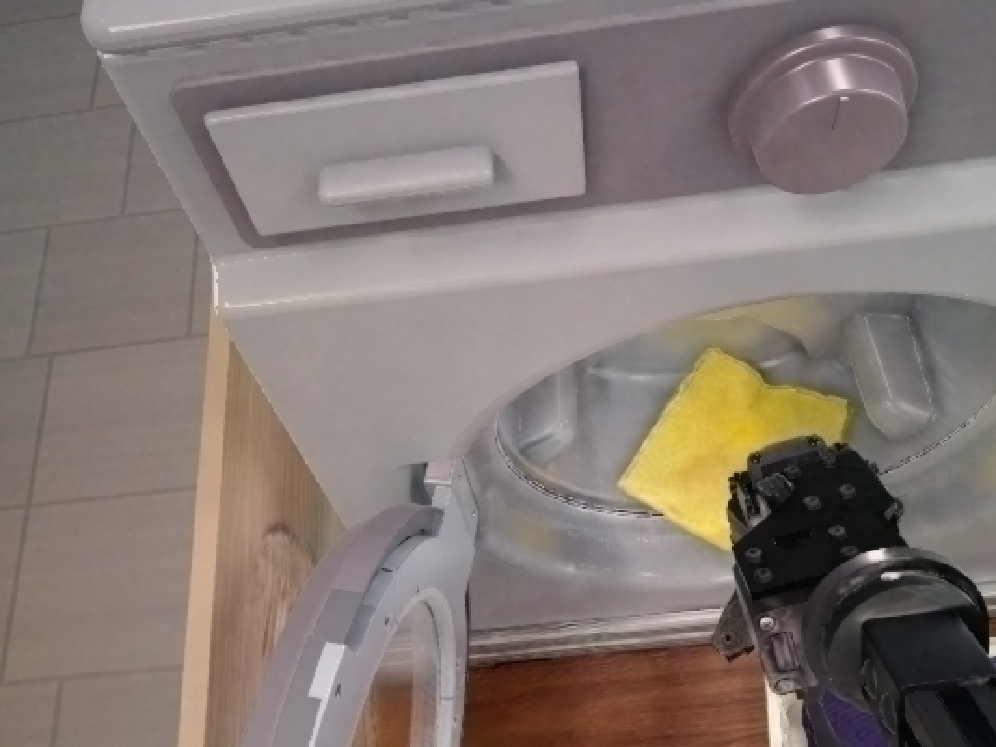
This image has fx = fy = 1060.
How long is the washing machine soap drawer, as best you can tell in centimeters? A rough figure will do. Around 10 centimetres.
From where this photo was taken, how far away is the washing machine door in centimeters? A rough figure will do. Around 37 centimetres.
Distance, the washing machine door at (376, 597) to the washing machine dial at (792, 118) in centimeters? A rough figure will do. Around 20 centimetres.
